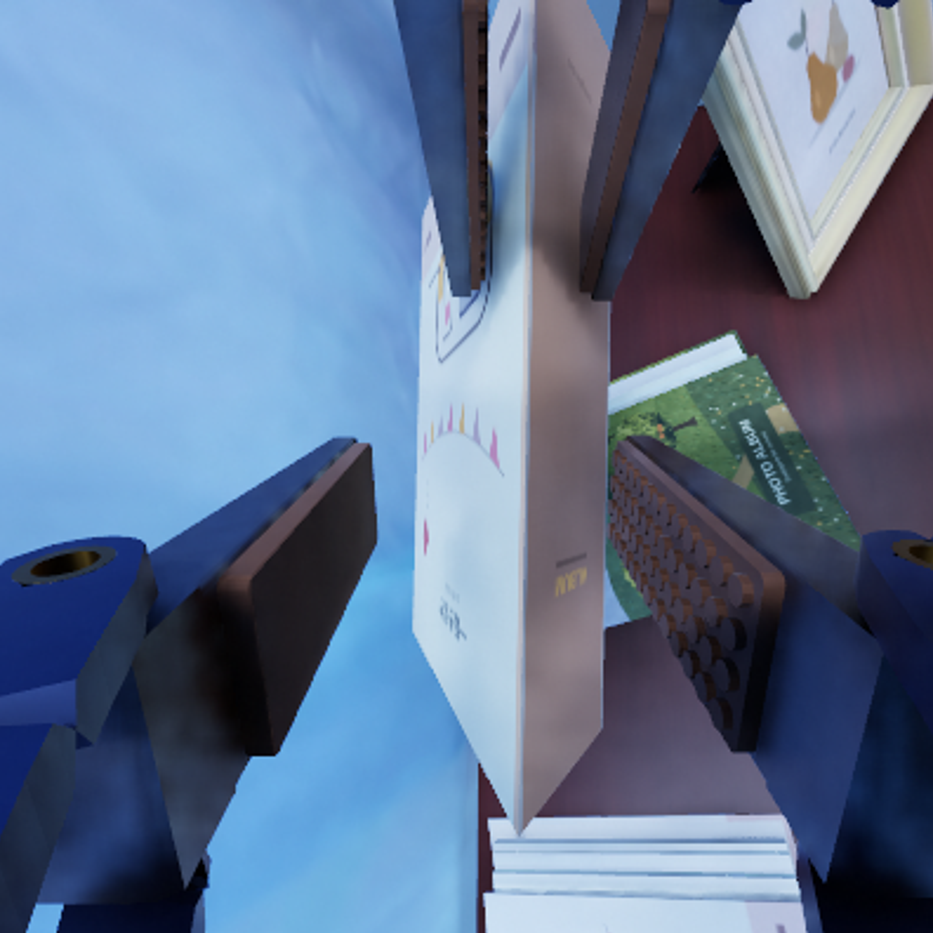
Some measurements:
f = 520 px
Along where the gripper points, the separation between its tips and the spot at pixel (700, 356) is twenty-six centimetres.
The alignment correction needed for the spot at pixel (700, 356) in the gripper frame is fifteen centimetres right and one centimetre up.
